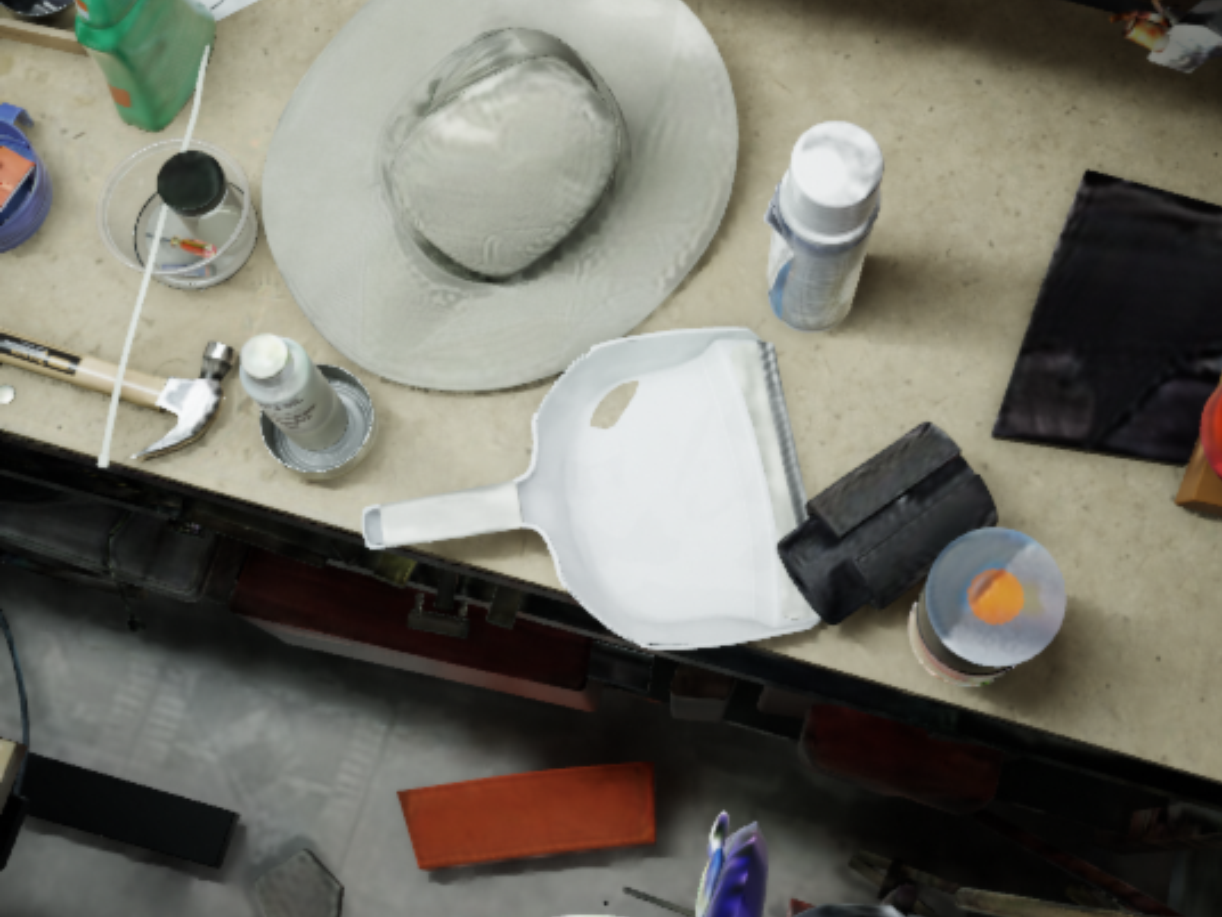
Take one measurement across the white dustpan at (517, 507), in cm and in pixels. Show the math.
True size ≈ 33.6 cm
Edges: (362, 525), (802, 476)
Size in pixels = √((802 − 362)² + (525 − 476)²) = 443 px
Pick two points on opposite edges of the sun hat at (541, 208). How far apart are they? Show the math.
True size ≈ 33.6 cm
Edges: (351, 18), (647, 314)
Size in pixels = √((647 − 351)² + (314 − 18)²) = 419 px
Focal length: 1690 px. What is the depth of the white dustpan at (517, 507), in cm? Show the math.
Distance from the camera = focal length × true size ÷ size in pixels = 1690 × 33.6 ÷ 443 = 128.2 cm
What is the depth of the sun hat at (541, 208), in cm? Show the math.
Distance from the camera = focal length × true size ÷ size in pixels = 1690 × 33.6 ÷ 419 = 135.5 cm
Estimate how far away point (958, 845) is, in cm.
210.8
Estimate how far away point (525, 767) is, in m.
2.131
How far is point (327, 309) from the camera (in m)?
1.317
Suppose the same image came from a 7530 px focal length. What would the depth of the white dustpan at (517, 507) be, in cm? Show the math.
Distance from the camera = focal length × true size ÷ size in pixels = 7530 × 33.6 ÷ 443 = 571.1 cm
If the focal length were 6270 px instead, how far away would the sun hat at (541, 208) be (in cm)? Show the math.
Distance from the camera = focal length × true size ÷ size in pixels = 6270 × 33.6 ÷ 419 = 502.8 cm
